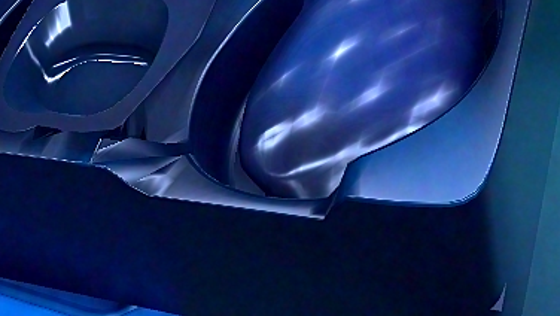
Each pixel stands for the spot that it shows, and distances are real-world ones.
Question: Measure how far the spot at (128, 172) and the spot at (82, 224) are from each other. Roughly is fine.
Answer: 4 centimetres

Question: depth check: the spot at (27, 155) vs the spot at (328, 42), which is farther
Answer: The spot at (328, 42)

Question: Could you figure out which of the spot at (128, 172) and the spot at (392, 191) is farther away?
Answer: The spot at (128, 172)

Question: Where along the depth axis is the spot at (75, 193), counting from the camera? Roughly is fine.
Answer: 26 centimetres

